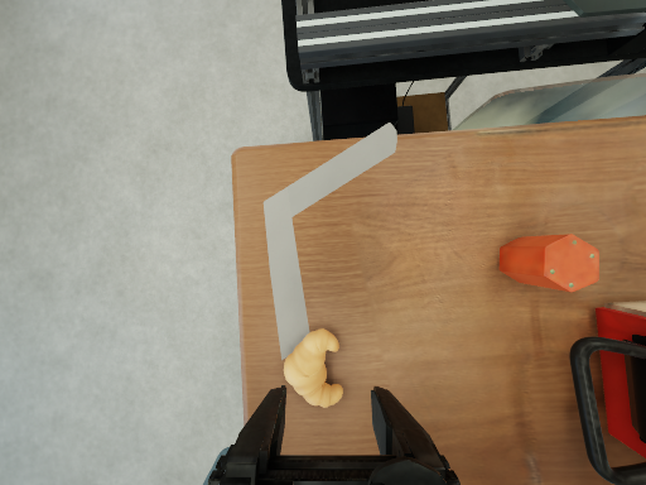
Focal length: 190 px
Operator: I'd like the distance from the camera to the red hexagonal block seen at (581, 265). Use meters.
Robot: 0.14 m
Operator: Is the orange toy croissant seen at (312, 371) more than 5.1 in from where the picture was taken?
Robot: yes
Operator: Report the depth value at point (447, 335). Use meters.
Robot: 0.18 m
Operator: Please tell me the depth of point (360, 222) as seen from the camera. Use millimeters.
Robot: 186 mm
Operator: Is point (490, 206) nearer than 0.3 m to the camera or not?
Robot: yes
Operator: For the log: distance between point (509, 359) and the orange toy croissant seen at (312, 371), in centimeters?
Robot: 18 cm
